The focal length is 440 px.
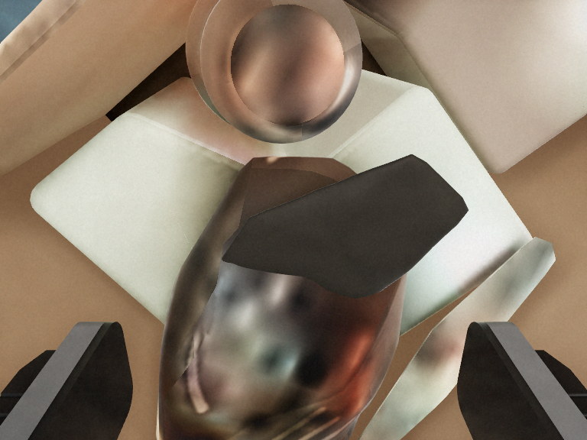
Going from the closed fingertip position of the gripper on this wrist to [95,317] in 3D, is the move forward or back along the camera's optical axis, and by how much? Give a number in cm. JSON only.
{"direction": "forward", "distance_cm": 3.4}

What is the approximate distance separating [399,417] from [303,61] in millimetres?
102

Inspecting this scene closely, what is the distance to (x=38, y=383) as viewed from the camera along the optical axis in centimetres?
6.8

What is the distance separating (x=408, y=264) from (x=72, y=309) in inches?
3.48

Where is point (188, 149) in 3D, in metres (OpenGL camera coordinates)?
(-0.026, 0.018, -0.110)

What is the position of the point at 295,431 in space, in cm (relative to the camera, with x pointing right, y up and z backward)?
(0.0, -5.1, -10.6)

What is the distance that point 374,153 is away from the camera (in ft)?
0.376

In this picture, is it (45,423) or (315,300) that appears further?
(315,300)

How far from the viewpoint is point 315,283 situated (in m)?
0.094

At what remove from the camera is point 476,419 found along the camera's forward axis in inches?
3.25

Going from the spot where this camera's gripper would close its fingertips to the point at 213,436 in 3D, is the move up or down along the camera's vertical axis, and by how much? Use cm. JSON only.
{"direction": "down", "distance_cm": 2.2}

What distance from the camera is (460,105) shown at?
6.27 inches

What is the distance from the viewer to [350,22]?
6.9 centimetres

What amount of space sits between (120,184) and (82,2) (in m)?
0.056

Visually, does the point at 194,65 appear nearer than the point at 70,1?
No

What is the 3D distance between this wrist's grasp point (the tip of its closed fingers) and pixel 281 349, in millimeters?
5

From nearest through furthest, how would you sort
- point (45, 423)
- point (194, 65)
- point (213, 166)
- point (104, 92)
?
point (45, 423) → point (194, 65) → point (213, 166) → point (104, 92)

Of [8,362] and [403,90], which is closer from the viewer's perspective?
[8,362]

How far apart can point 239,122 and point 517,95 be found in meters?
0.129

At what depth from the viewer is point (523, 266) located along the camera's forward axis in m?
0.121

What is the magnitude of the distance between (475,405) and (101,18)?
0.319 feet

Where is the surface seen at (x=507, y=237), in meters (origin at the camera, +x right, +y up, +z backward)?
(0.062, -0.005, -0.128)

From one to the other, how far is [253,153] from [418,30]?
7.2cm

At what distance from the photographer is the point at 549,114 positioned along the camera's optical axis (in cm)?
16.4

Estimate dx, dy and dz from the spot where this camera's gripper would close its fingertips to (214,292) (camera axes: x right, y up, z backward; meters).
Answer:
(-0.017, 0.013, -0.003)

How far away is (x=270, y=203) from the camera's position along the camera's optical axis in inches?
3.73

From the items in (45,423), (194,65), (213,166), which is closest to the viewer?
(45,423)
